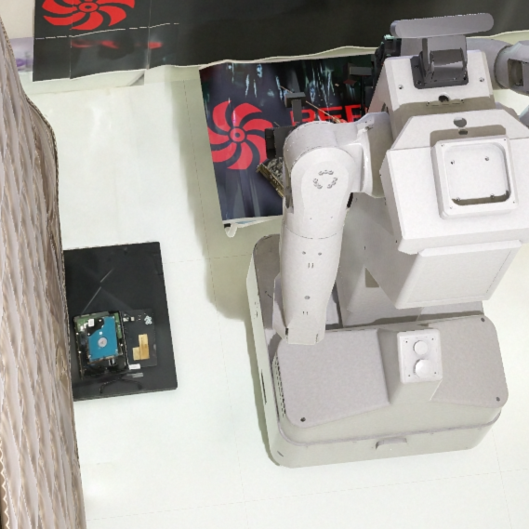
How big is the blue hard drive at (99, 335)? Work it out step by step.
Physical size ~ 11.9 cm
Opposite edges: (98, 317), (103, 367)
Size in the image = sqrt((103 - 98)**2 + (367 - 317)**2) = 50 px
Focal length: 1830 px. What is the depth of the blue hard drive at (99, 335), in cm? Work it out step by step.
Distance from the camera = focal length * physical size / size in the image = 1830 * 11.9 / 50 = 435.5 cm
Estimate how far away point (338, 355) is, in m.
3.869
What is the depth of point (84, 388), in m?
4.235
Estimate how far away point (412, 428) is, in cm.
397.6
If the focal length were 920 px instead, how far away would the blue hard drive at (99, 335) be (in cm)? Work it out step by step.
Distance from the camera = focal length * physical size / size in the image = 920 * 11.9 / 50 = 219.0 cm
